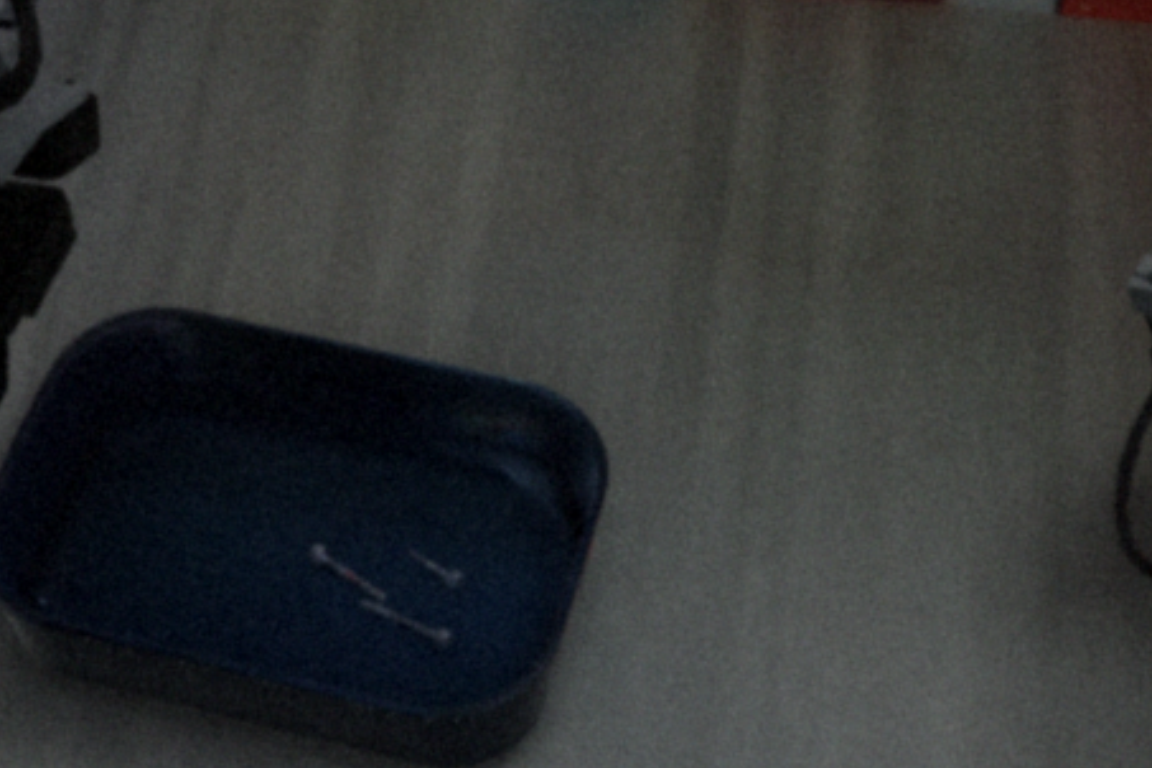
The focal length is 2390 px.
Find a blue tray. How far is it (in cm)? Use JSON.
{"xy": [209, 474], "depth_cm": 106.4}
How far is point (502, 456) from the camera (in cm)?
105.5
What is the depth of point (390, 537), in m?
1.041
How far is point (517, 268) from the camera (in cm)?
113.7
